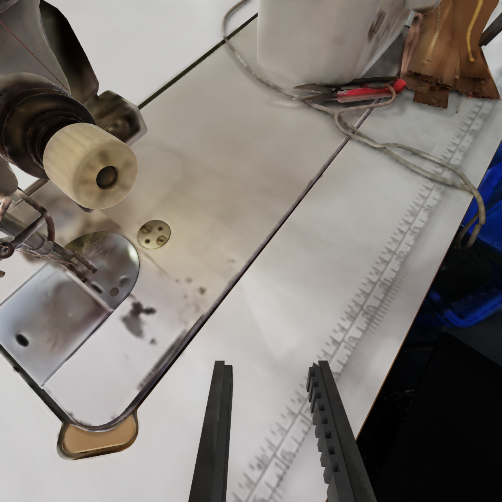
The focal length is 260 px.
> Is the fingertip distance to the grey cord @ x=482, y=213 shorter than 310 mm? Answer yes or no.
Yes
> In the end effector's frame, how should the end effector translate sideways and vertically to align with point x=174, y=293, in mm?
Left by 60 mm; down by 22 mm
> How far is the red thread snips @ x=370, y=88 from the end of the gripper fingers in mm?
272 mm
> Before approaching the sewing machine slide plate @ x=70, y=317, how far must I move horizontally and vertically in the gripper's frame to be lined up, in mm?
Left by 127 mm; down by 32 mm
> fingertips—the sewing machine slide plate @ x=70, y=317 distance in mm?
147 mm
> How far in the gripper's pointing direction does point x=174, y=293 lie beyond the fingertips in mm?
79 mm
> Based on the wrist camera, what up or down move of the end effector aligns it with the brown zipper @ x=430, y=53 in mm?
Up by 138 mm
